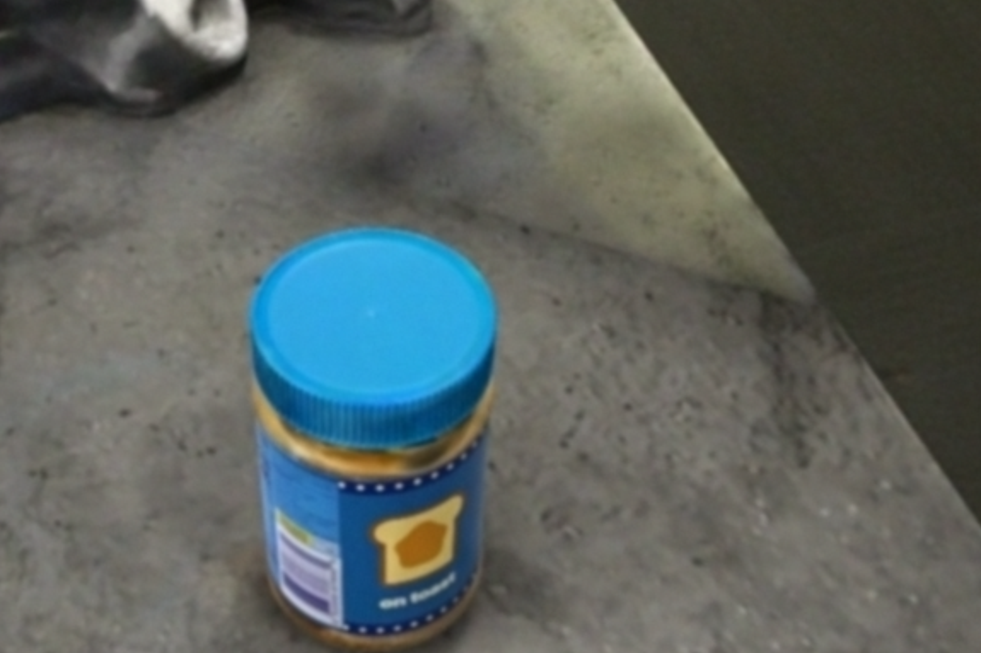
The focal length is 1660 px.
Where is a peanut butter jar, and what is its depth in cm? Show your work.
Location: (330, 549)
Edges: (264, 509), (482, 514)
Size in pixels = √((482 − 264)² + (514 − 509)²) = 218 px
Real size ≈ 7.0 cm
Depth = focal length × real size ÷ size in pixels = 1660 × 7.0 ÷ 218 = 53.3 cm
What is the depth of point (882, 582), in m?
0.578
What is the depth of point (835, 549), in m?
0.587
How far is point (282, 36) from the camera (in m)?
0.781
